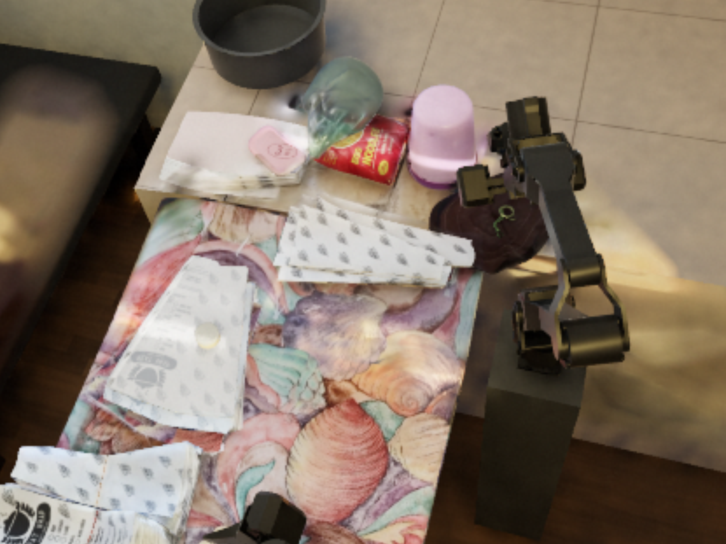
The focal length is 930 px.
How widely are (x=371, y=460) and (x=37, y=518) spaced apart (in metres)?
0.497

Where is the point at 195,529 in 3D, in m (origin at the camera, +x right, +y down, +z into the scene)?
(-0.246, 0.374, 1.365)

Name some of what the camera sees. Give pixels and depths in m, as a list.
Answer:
- green plastic bag (343, 86): 1.676 m
- cooking pot (265, 18): 1.886 m

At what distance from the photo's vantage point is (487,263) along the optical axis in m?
1.535

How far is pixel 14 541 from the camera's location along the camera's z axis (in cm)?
133.5

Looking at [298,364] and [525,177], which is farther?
[298,364]

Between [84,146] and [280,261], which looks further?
[84,146]

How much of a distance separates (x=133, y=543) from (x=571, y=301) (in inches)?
27.39

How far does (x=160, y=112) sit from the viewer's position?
2.656 meters

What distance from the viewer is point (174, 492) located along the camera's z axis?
1.358 metres

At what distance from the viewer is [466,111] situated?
151.1cm

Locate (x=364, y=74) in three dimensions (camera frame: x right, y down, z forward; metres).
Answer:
(0.003, -0.366, 1.703)

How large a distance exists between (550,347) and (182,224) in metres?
0.680

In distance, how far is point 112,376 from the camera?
1.483 meters

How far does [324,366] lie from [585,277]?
0.521 metres

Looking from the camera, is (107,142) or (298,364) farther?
(107,142)

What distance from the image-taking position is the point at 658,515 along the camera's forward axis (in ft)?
6.731

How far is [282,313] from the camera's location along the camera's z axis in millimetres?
1539
